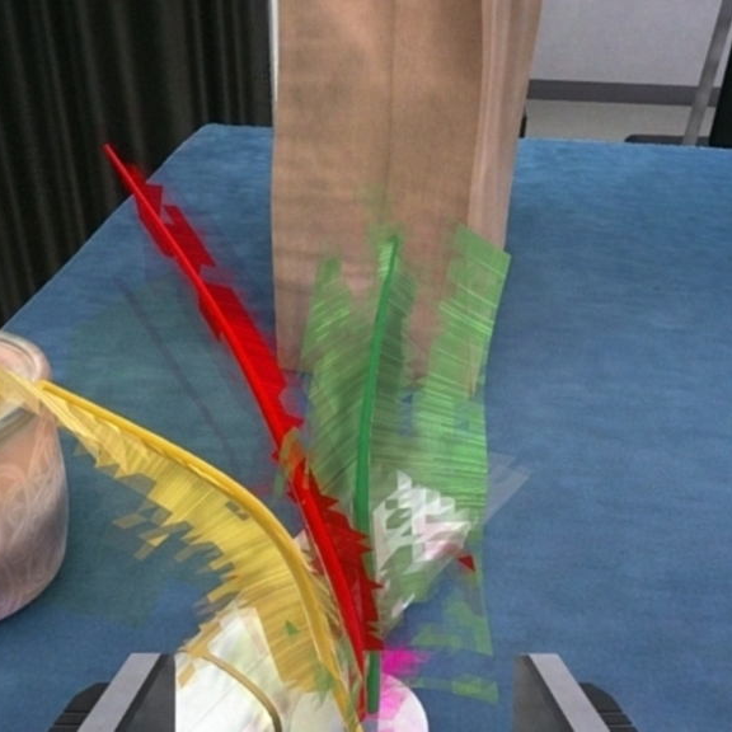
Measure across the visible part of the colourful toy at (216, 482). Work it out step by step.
True size ≈ 12.2 cm
Opposite edges: (210, 712), (225, 165)
Apparent size = √((225 − 210)² + (712 − 165)²) = 547 px
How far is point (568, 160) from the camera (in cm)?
76.8
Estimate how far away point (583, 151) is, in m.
0.792
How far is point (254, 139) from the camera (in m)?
0.806
